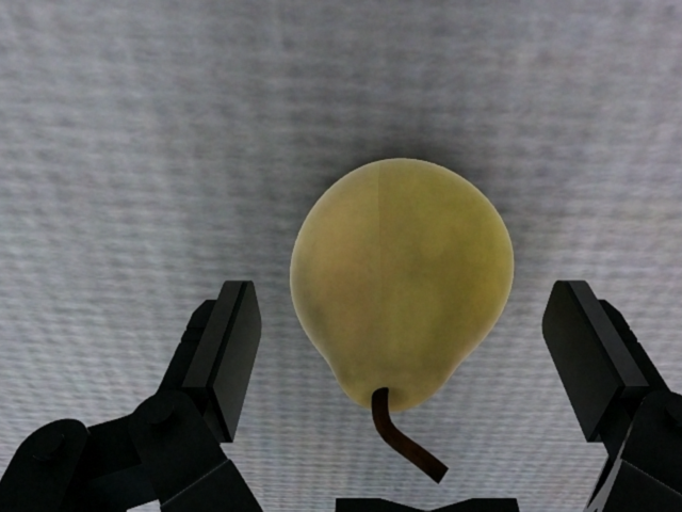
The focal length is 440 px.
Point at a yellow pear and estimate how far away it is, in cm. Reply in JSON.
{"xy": [393, 254], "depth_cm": 11.1}
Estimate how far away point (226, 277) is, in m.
0.195
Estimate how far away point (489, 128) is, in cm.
15.3
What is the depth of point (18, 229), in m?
0.180
